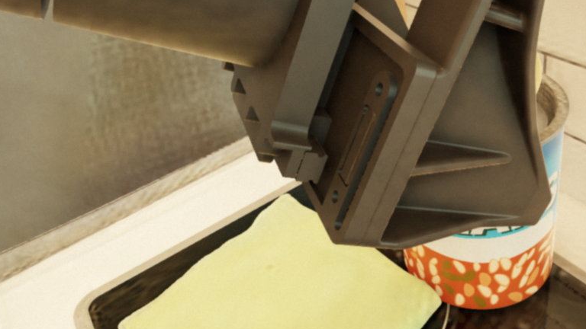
- sensor-to-spot at pixel (122, 231) distance: 32 cm
- range to the spot at pixel (444, 135): 15 cm
- camera range to the spot at pixel (322, 34): 13 cm
- the spot at pixel (362, 230) or the spot at pixel (545, 156) farther away: the spot at pixel (545, 156)
- the spot at pixel (387, 8) depth: 21 cm
